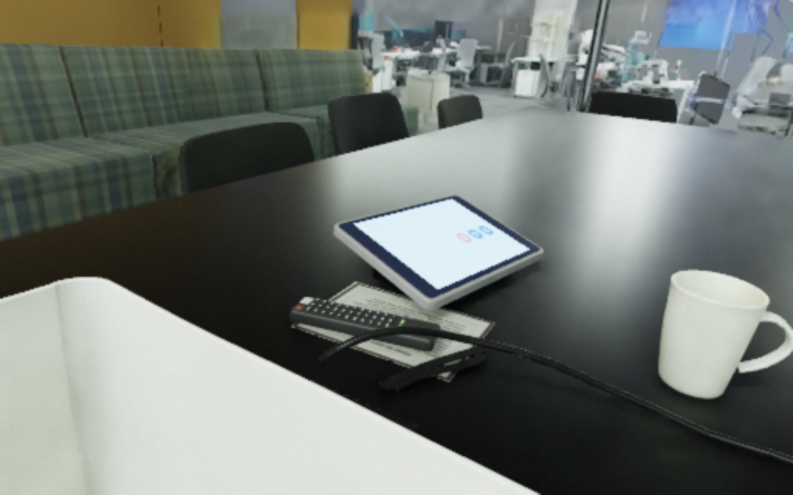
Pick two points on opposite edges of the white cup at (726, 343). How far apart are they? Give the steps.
Real size ≈ 11.9 cm
Endpoints: (717, 397), (737, 278)
Apparent size = sqrt((737 - 717)^2 + (397 - 278)^2) = 121 px
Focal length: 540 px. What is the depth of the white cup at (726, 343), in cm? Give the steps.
Depth = focal length * real size / apparent size = 540 * 11.9 / 121 = 53.1 cm
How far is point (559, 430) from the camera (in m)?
0.475
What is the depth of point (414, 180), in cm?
126.8
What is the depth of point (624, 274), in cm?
81.6
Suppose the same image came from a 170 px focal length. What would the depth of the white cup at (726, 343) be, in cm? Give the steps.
Depth = focal length * real size / apparent size = 170 * 11.9 / 121 = 16.7 cm
